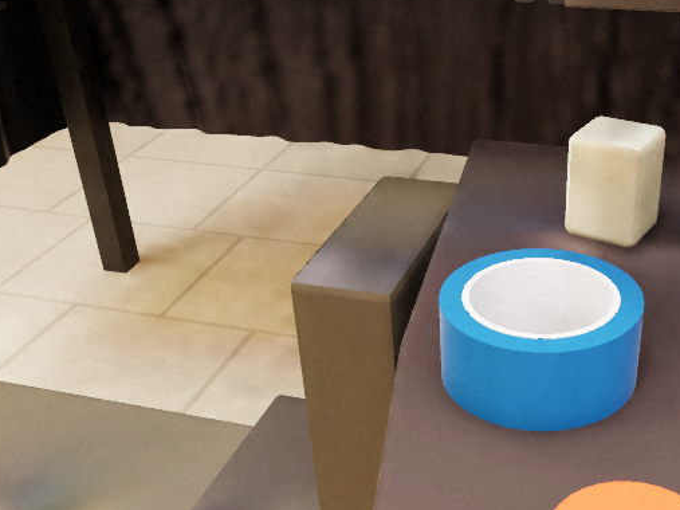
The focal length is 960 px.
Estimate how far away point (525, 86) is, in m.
1.448
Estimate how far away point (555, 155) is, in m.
0.754
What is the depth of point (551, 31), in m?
1.386
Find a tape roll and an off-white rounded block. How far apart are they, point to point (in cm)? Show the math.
Tape roll: pixel (549, 326), depth ~ 53.3 cm
Off-white rounded block: pixel (612, 215), depth ~ 60.9 cm
Difference across the image ~ 8.7 cm
Depth difference = 60.9 - 53.3 = 7.6 cm
Total distance = sqrt(difference across the image**2 + depth difference**2) = sqrt(8.7**2 + 7.6**2) = 11.6 cm
